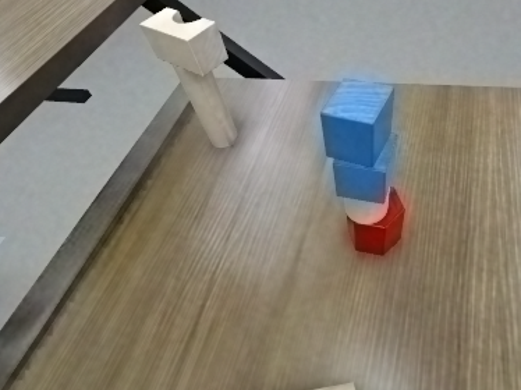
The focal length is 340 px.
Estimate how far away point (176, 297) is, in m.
0.265
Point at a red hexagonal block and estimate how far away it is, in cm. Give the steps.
Position in the image: (379, 241)
Endpoints: (352, 244), (405, 208)
Size in the image = sqrt((405 - 352)^2 + (244 - 208)^2) = 64 px
Physical size: about 4.9 cm
Distance = focal length * physical size / size in the image = 340 * 4.9 / 64 = 26.0 cm
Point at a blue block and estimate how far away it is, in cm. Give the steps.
Position in the image: (351, 119)
Endpoints: (349, 161), (363, 80)
Size in the image = sqrt((363 - 349)^2 + (161 - 80)^2) = 82 px
Physical size: about 4.0 cm
Distance = focal length * physical size / size in the image = 340 * 4.0 / 82 = 16.6 cm
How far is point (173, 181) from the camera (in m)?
0.336
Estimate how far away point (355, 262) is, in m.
0.260
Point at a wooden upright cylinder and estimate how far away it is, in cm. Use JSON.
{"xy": [215, 113], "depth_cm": 31.8}
